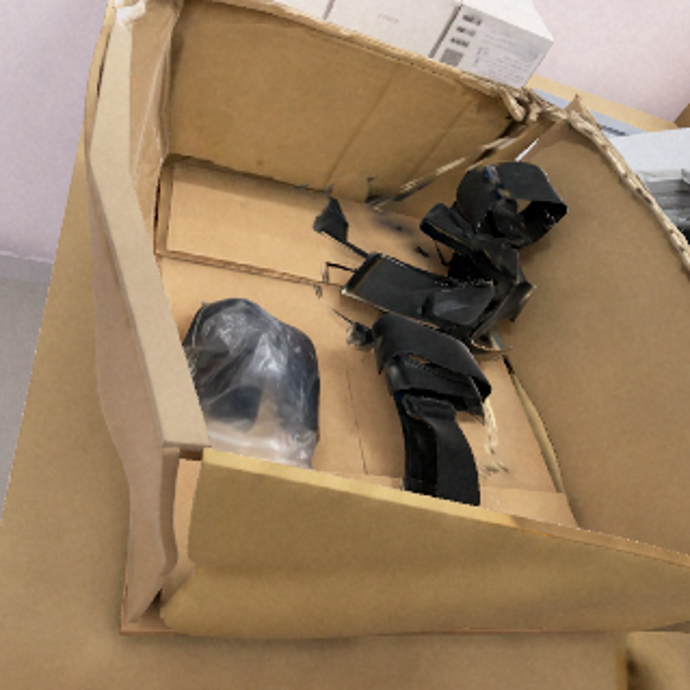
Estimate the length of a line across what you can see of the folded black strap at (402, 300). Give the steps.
True size ≈ 12.7 cm
Edges: (342, 289), (499, 320)
Size in pixels = √((499 - 342)² + (320 - 289)²) = 160 px
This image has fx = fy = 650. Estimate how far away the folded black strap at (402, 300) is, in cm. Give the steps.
Distance from the camera = focal length · true size / size in pixels = 650 · 12.7 / 160 = 51.6 cm
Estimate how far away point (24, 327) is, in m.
1.320
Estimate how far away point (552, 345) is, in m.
0.523
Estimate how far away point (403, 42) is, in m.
0.720
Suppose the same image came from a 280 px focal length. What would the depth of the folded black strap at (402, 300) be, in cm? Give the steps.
Distance from the camera = focal length · true size / size in pixels = 280 · 12.7 / 160 = 22.2 cm
